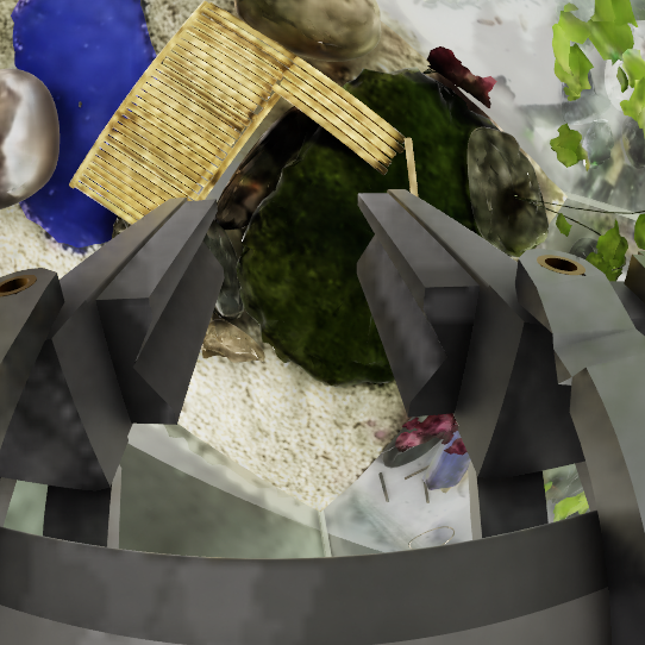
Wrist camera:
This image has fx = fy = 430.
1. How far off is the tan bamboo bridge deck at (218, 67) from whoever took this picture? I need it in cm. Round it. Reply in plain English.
In camera coordinates, the tan bamboo bridge deck at (218, 67) has a depth of 15 cm.
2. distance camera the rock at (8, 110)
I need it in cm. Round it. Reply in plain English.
The distance from the camera to the rock at (8, 110) is 14 cm.
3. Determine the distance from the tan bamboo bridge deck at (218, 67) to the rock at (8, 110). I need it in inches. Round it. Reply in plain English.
In the real scene, the tan bamboo bridge deck at (218, 67) and the rock at (8, 110) are separated by 4 in, point to point.
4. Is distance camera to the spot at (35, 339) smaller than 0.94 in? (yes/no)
No.
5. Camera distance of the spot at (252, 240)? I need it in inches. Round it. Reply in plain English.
The range from the camera to the spot at (252, 240) is 7 in.
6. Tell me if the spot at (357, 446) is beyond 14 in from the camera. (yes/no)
No.
